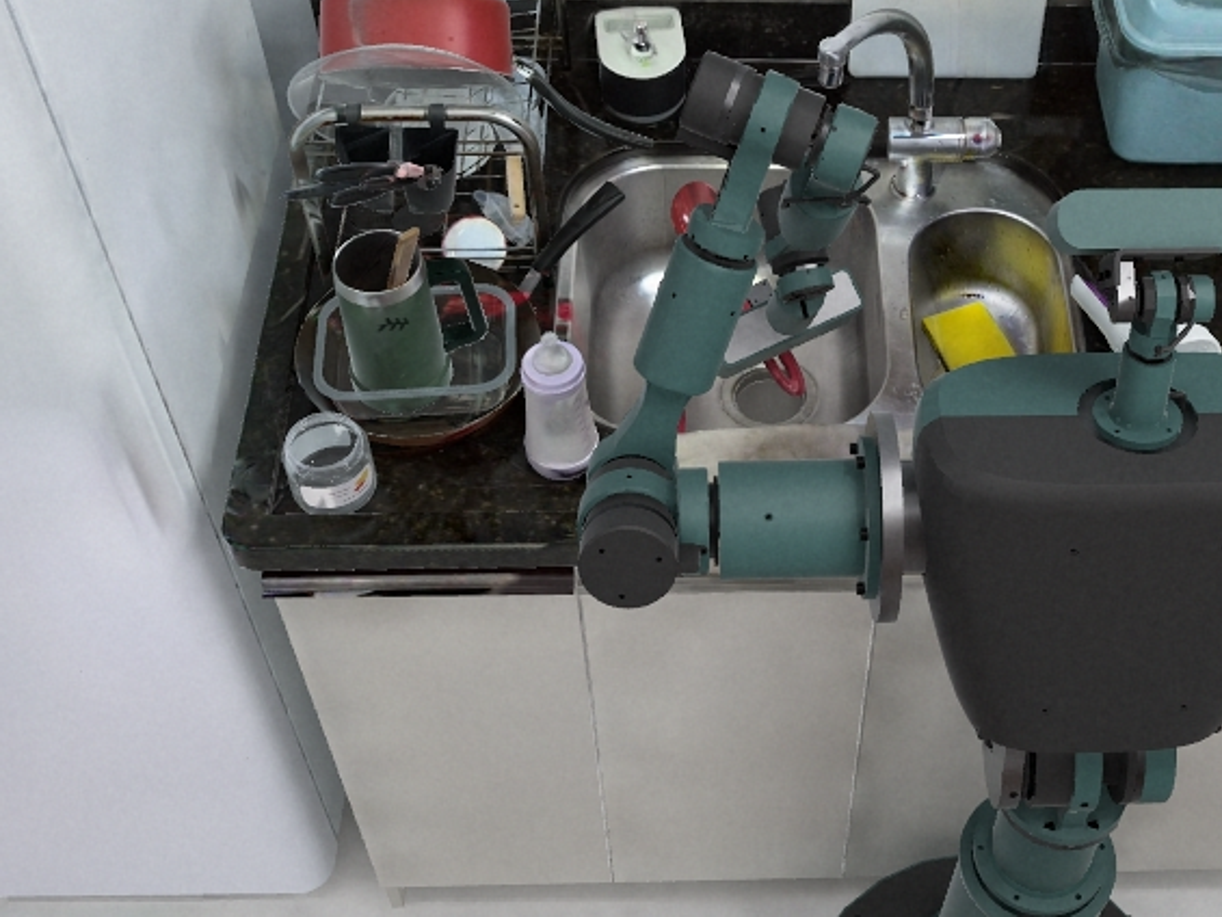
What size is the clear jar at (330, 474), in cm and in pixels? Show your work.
Actual size ≈ 10.2 cm
Edges: (315, 413), (341, 514)
Apparent size = √((341 - 315)² + (514 - 413)²) = 104 px
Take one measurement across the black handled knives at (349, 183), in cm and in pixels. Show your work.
Actual size ≈ 14.5 cm
Edges: (279, 197), (438, 167)
Apparent size = √((438 - 279)² + (197 - 167)²) = 162 px
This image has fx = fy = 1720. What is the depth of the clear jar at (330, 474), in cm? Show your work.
Depth = focal length × actual size / apparent size = 1720 × 10.2 / 104 = 168.7 cm
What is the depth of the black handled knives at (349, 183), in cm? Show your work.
Depth = focal length × actual size / apparent size = 1720 × 14.5 / 162 = 154.0 cm
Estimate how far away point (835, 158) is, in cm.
125.1
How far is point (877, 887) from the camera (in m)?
2.137
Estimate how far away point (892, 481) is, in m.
1.284
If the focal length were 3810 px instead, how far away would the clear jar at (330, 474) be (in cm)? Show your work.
Depth = focal length × actual size / apparent size = 3810 × 10.2 / 104 = 373.7 cm
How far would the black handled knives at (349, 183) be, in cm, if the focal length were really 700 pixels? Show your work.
Depth = focal length × actual size / apparent size = 700 × 14.5 / 162 = 62.7 cm
